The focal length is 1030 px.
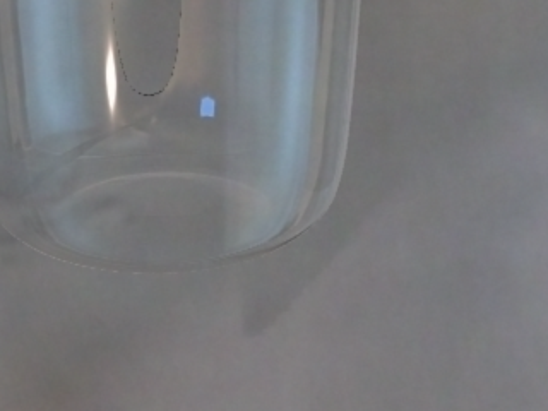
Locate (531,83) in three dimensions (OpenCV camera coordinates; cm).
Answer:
(5.2, -2.5, 20.8)

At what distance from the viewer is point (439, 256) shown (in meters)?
0.219

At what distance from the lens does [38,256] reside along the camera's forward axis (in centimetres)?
20.2

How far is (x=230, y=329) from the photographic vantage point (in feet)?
0.710

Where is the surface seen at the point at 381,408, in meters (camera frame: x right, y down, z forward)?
(0.024, 0.045, 0.231)

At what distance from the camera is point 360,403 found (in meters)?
0.229

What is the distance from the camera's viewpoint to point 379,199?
0.693 ft

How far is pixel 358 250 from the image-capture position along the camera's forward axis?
215 millimetres

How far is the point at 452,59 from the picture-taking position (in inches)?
7.98

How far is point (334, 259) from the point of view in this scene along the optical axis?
0.704ft

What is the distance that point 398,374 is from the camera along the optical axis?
8.99 inches
